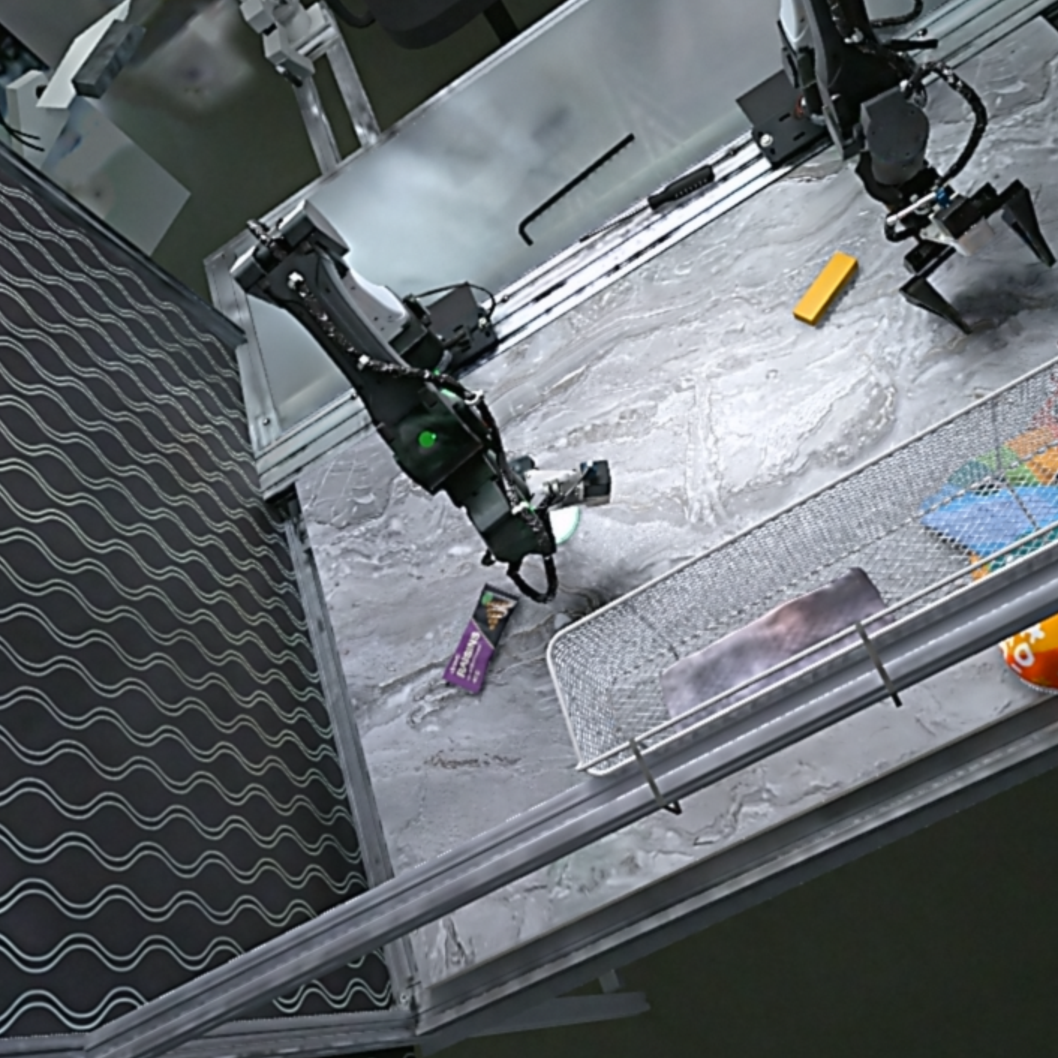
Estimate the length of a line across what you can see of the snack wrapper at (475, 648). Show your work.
Real size ≈ 12.4 cm
Edges: (459, 686), (502, 589)
Apparent size = √((502 − 459)² + (686 − 589)²) = 106 px
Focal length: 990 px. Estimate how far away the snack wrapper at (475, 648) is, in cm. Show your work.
Distance from the camera = focal length × real size / apparent size = 990 × 12.4 / 106 = 115.8 cm
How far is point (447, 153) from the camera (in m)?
1.488
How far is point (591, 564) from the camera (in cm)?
113.7
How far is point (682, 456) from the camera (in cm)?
113.8
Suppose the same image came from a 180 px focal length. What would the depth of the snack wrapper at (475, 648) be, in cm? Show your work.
Distance from the camera = focal length × real size / apparent size = 180 × 12.4 / 106 = 21.1 cm
